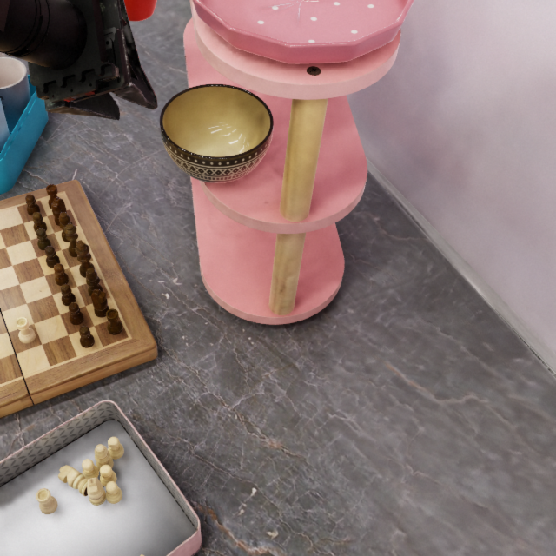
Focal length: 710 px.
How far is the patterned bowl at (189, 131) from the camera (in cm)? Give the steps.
Physical size ~ 10.6 cm
Opposite edges: (160, 133), (272, 133)
Apparent size = 272 - 160 = 112 px
Distance from the camera = focal length * physical size / apparent size = 710 * 10.6 / 112 = 67.2 cm
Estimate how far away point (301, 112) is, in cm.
59.6
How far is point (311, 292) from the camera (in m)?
0.858
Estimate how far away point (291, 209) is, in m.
0.690
